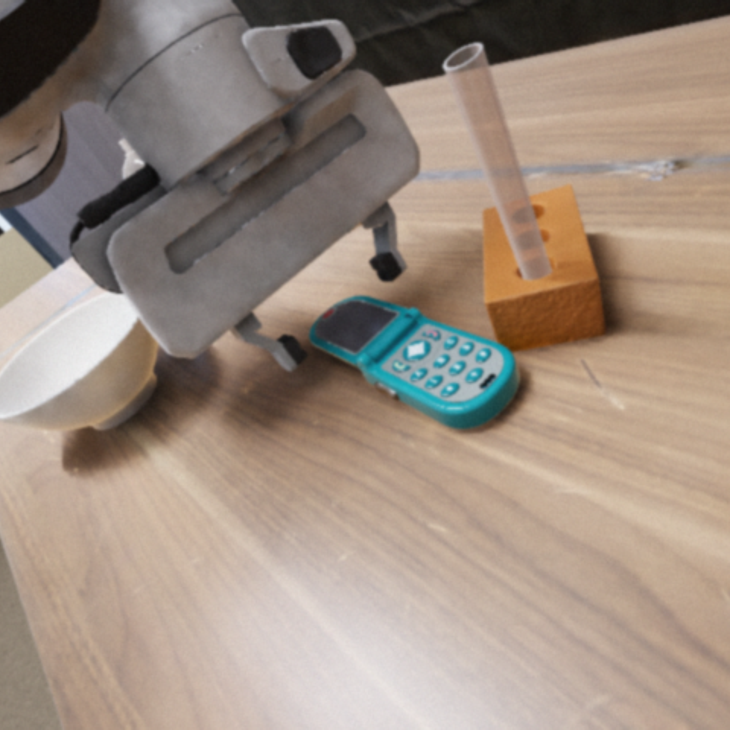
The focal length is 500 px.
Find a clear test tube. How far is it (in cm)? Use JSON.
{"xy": [476, 110], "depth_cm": 19.2}
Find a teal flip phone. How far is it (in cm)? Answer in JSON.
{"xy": [382, 349], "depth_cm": 29.6}
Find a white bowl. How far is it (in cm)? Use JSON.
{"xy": [99, 347], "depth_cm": 44.7}
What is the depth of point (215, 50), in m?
0.232
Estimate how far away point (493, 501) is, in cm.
22.2
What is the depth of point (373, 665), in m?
0.195
